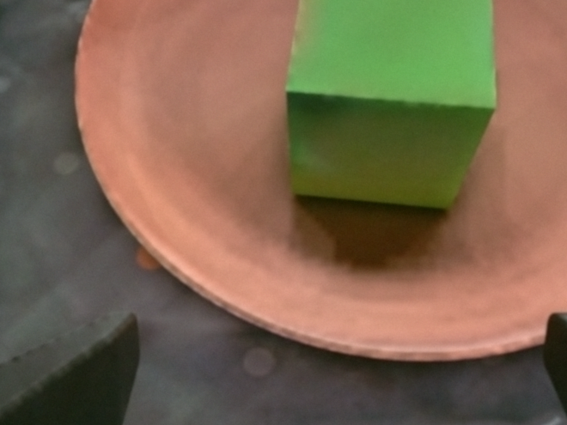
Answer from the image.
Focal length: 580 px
dist the green cube @ (415, 142) to point (490, 231)? 4.5 centimetres
Give me the depth of the green cube @ (415, 142). 15.0 centimetres
Can you estimate how far point (122, 149) is from point (174, 402)? 7.7 centimetres
How far is point (527, 373) located from point (368, 97)? 8.9 centimetres
What's the distance to point (490, 231) from the camera position? 17.6 centimetres
Work out how far point (368, 3) is from point (184, 401). 11.6 centimetres
